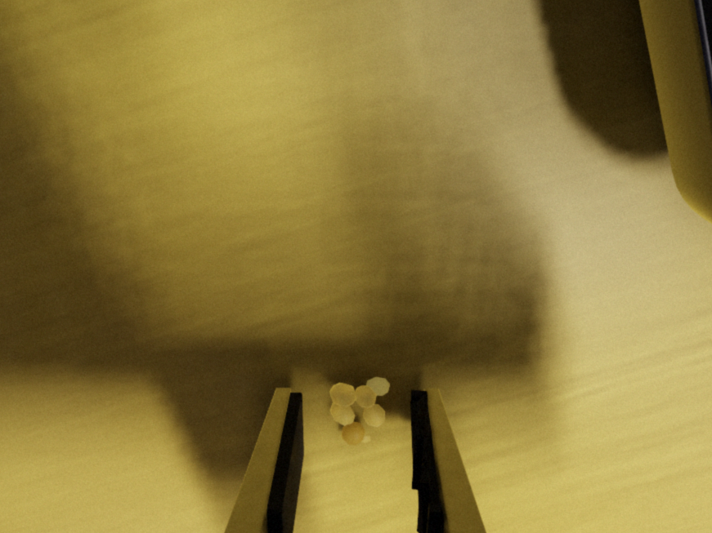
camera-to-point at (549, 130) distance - 16.4 centimeters.
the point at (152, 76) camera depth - 16.1 centimeters.
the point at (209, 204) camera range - 17.2 centimeters.
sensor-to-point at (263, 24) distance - 15.6 centimeters.
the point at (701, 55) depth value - 10.7 centimeters.
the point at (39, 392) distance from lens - 19.3 centimeters.
